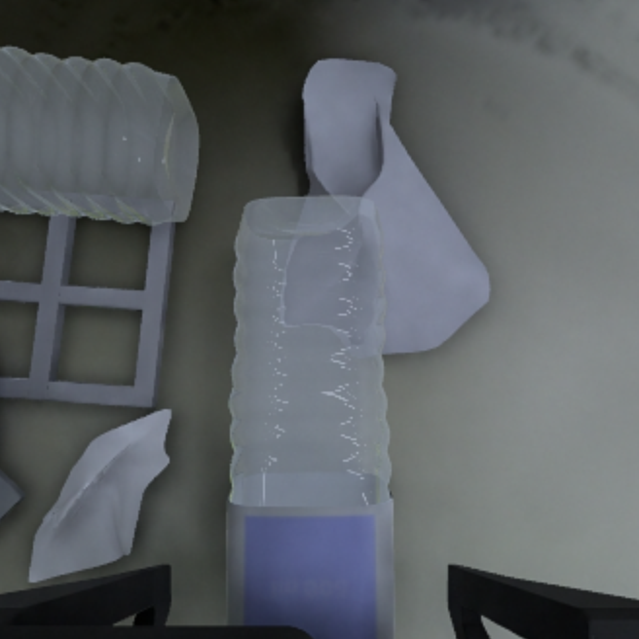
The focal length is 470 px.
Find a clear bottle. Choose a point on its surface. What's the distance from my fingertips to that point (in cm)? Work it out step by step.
Where the fingertips would meet: at (309, 585), depth ≈ 15.0 cm
Clear bottle: at (285, 525), depth ≈ 13.5 cm
Forward = object depth - fingertip depth = 13.5 - 15.0 = -1.5 cm
Right of the fingertips ≈ -0.7 cm
Down from the fingertips ≈ -2.6 cm
Distance = √(forward² + right² + down²) = √((-1.5)² + (-0.7)² + (-2.6)²) = 3.1 cm
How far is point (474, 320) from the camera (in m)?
0.20
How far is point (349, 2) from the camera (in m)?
0.21
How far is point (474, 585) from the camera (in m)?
0.12
